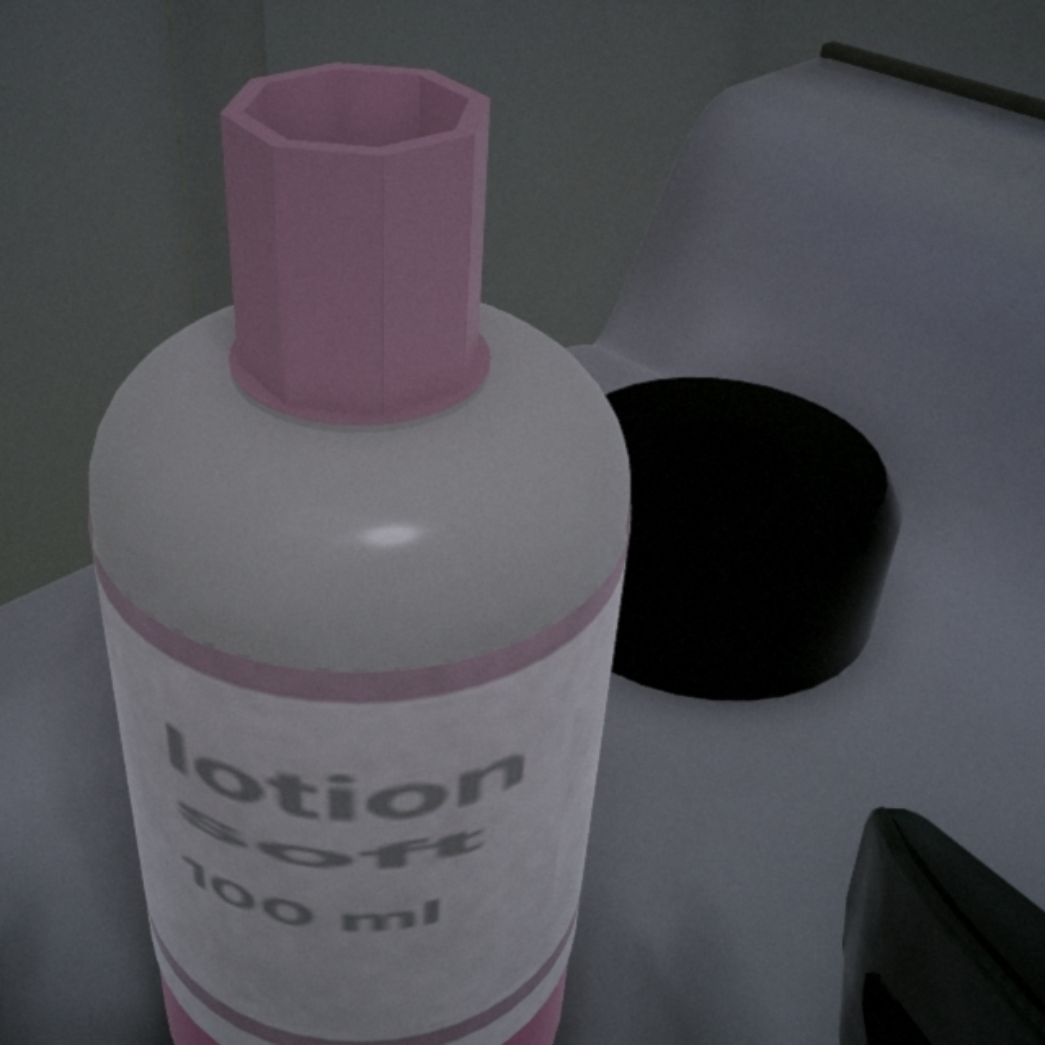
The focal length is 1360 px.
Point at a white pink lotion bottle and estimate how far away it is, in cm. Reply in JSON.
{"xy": [315, 722], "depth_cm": 9.7}
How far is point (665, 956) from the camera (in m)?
0.155
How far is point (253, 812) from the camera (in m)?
0.105
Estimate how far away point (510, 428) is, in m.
0.099
